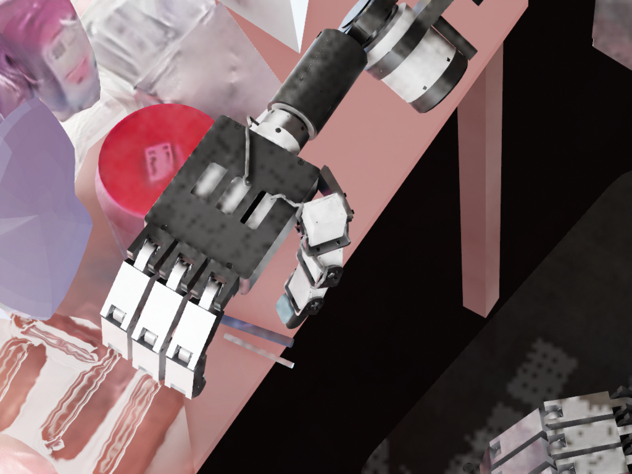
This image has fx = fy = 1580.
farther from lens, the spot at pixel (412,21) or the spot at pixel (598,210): spot at pixel (598,210)
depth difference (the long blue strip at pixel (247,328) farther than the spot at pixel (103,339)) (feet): 0.8
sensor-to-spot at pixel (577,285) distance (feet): 6.4
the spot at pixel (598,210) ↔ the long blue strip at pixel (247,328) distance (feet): 2.0
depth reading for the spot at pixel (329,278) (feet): 4.4
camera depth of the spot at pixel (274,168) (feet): 4.3
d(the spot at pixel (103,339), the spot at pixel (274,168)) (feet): 0.7
